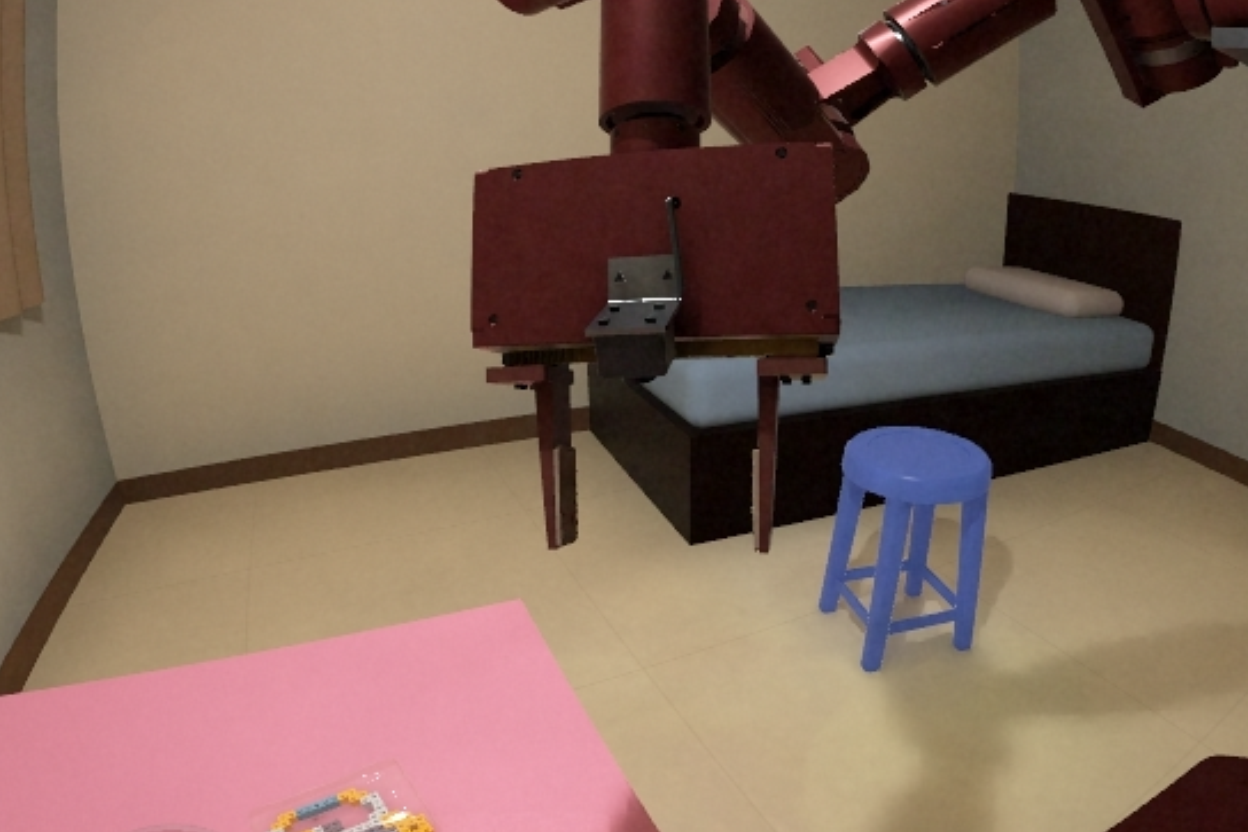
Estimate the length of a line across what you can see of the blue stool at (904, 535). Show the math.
Actual size ≈ 43.3 cm
Endpoints: (894, 634), (917, 426)
Size in pixels = √((917 − 894)² + (634 − 426)²) = 209 px
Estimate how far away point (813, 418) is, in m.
1.959
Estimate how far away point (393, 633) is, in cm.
60.3
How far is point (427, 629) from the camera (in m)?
0.611
